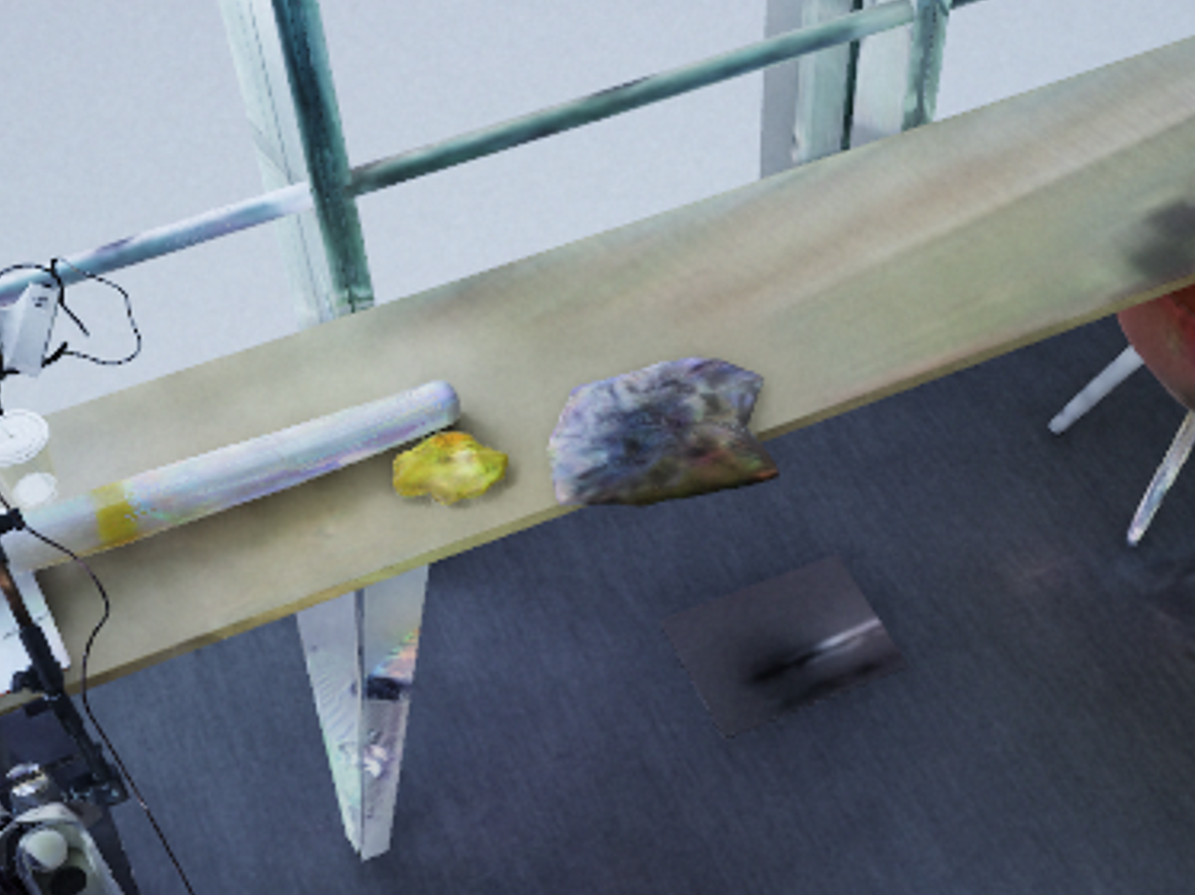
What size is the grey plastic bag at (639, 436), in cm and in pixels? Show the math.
Physical span ~ 28.3 cm
Edges: (550, 453), (750, 416)
Apparent span = sqrt((750 - 550)**2 + (453 - 416)**2) = 203 px
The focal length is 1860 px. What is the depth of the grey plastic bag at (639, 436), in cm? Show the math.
Distance from the camera = focal length * physical span / apparent span = 1860 * 28.3 / 203 = 259.3 cm
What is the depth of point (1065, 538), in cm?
333.0
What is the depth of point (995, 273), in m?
2.757
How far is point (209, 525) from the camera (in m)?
2.512
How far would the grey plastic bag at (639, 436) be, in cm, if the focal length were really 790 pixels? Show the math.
Distance from the camera = focal length * physical span / apparent span = 790 * 28.3 / 203 = 110.1 cm
